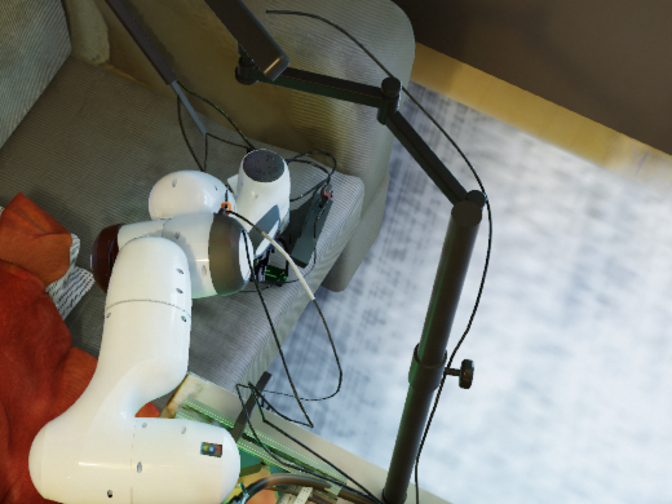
The camera sees point (76, 88) at a depth of 3.03 m.
Point (319, 462) lies at roughly 2.26 m from the camera.
From the viewpoint of this photo, point (60, 456) is 1.81 m away.
The image puts point (133, 242) at a depth of 1.96 m.
In camera coordinates, point (52, 189) has a depth of 2.90 m.
